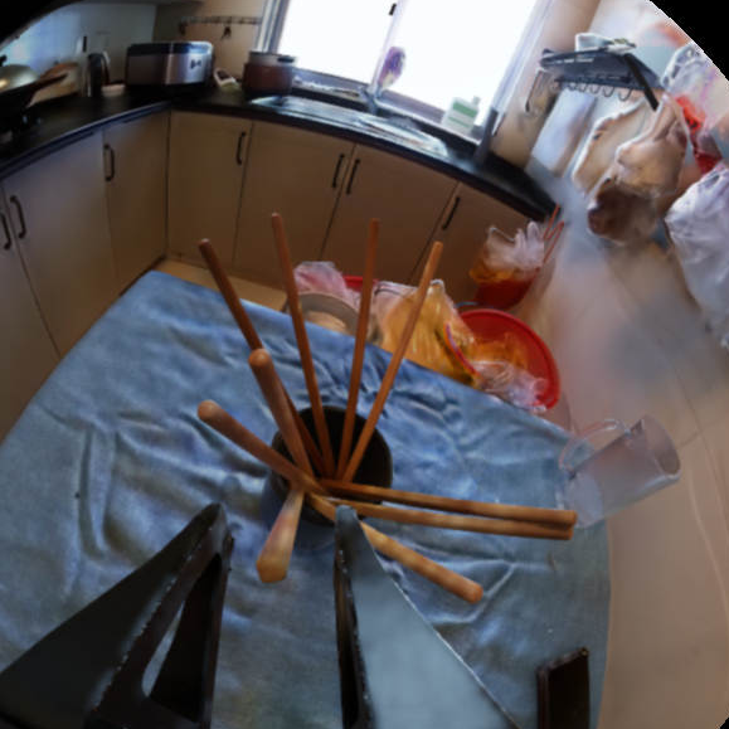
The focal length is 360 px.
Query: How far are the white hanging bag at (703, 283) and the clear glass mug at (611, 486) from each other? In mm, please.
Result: roughly 379 millimetres
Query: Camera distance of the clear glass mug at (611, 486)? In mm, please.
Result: roughly 317 millimetres
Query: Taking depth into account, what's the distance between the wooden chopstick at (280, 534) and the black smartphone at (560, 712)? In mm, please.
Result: roughly 394 millimetres
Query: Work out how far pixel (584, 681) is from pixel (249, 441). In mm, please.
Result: roughly 442 millimetres
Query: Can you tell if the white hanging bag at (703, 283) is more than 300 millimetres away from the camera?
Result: yep
